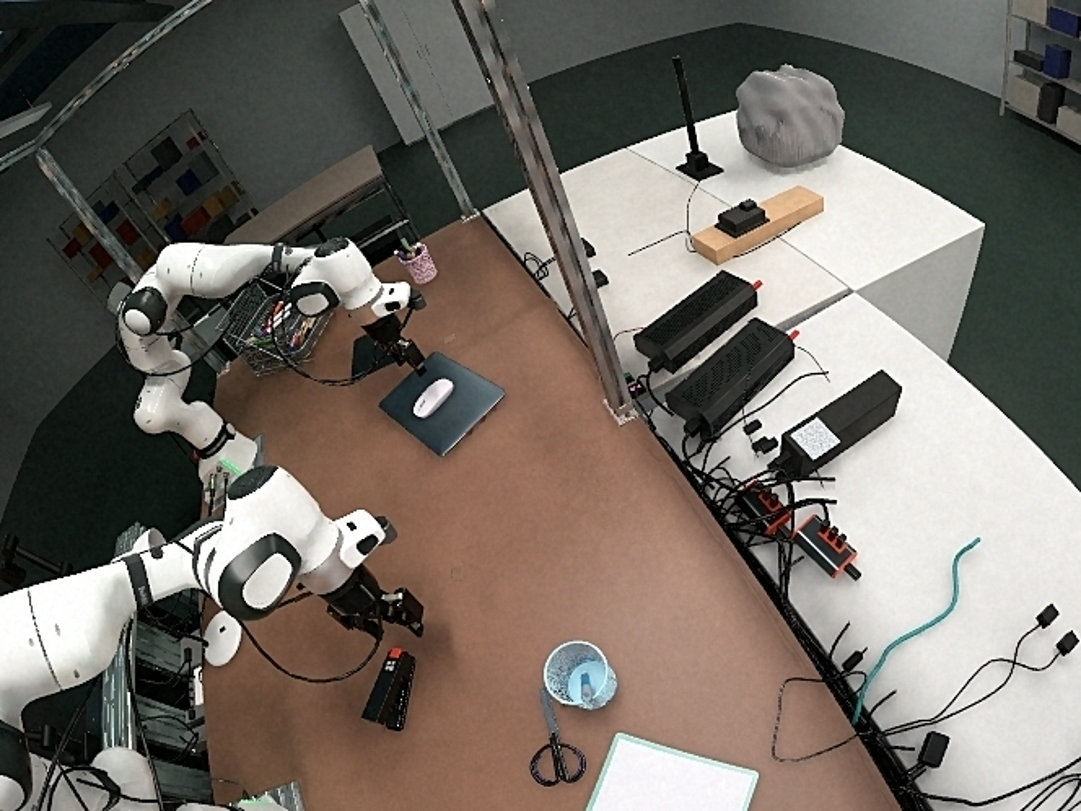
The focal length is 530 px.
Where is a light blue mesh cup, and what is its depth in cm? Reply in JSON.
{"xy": [573, 688], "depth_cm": 79.7}
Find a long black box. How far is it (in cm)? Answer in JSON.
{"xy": [816, 430], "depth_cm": 83.3}
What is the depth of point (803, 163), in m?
1.407
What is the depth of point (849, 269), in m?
1.133
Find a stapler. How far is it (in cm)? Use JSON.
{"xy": [391, 696], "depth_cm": 81.6}
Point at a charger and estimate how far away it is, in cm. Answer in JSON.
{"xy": [723, 378], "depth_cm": 98.3}
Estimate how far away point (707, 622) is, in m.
0.796
